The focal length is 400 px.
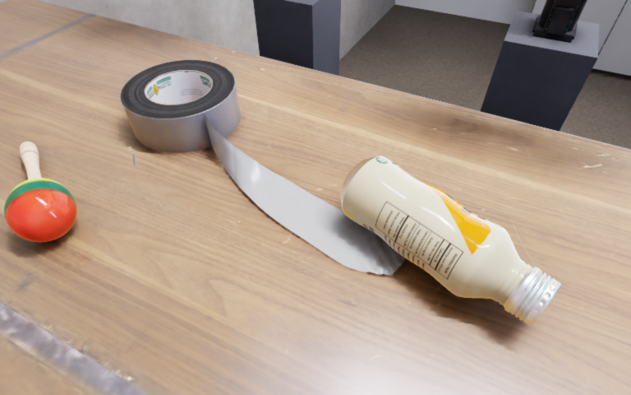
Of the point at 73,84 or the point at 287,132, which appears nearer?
the point at 287,132

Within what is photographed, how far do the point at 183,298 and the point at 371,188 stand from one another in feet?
0.602

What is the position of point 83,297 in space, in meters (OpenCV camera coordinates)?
(-0.196, 0.084, 0.335)

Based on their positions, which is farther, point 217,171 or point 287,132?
point 287,132

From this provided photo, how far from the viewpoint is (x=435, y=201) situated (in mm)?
317

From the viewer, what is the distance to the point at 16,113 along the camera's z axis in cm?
52.6

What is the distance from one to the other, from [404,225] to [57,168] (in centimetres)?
39.2

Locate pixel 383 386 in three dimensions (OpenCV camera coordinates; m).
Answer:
(0.048, 0.134, 0.283)

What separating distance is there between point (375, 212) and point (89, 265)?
0.259m

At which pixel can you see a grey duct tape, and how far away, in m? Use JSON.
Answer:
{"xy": [200, 100], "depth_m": 0.454}

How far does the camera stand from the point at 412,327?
0.313m

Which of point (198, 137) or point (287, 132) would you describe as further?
point (287, 132)

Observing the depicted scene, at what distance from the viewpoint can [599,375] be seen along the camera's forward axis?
28.6cm

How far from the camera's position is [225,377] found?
0.946ft

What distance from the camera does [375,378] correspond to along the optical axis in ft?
0.939

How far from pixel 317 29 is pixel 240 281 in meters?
0.649

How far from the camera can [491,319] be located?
0.317m

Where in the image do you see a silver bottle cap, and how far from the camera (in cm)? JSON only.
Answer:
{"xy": [529, 291], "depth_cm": 27.6}

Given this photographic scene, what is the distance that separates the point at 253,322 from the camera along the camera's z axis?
31.8cm
